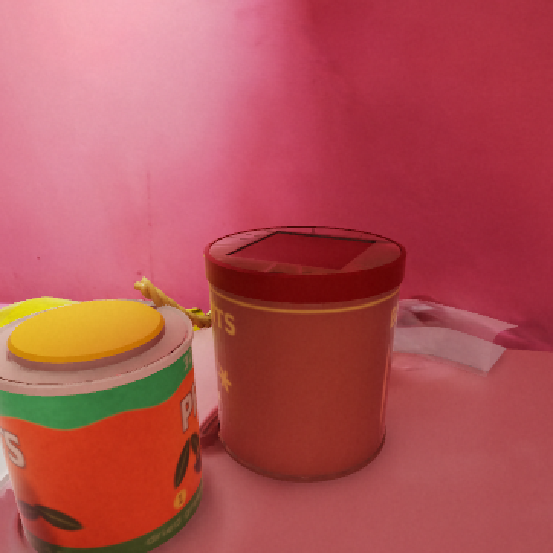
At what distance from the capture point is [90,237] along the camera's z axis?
0.561m

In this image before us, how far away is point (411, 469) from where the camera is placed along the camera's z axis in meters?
0.304

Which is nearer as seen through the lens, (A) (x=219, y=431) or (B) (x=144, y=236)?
(A) (x=219, y=431)

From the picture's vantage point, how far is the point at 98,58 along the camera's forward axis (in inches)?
19.84

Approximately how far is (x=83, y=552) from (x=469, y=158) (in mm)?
452

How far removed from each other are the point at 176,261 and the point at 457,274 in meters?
0.308

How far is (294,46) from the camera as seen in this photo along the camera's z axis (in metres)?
0.475

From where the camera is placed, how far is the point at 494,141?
1.548 feet

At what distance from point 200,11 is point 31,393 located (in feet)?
1.331

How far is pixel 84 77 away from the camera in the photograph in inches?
20.12

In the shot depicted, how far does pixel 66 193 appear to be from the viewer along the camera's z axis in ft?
1.804

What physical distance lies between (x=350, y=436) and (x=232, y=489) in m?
0.080

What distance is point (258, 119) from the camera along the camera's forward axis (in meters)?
0.498

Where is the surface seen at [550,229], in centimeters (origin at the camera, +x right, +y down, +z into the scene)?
(27.2, -4.4, 48.6)

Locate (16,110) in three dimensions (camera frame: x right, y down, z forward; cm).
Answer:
(-27.5, -17.2, 53.2)
